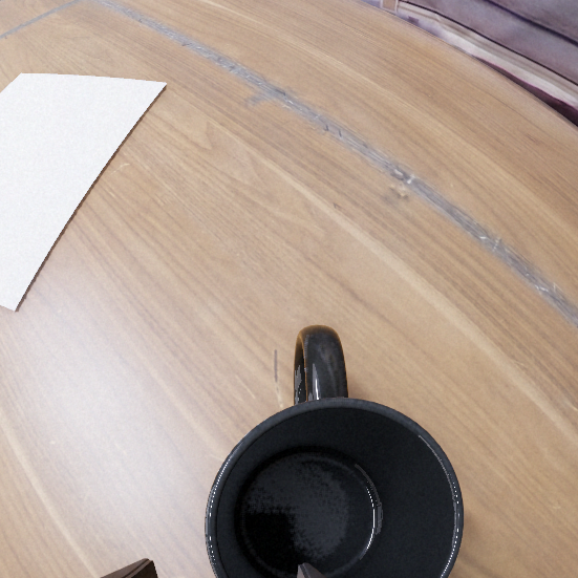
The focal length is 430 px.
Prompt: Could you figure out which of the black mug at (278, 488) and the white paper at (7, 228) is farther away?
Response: The white paper

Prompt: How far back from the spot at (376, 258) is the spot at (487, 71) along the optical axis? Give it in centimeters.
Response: Around 15.2 cm

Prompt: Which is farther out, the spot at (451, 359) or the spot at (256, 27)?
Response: The spot at (256, 27)

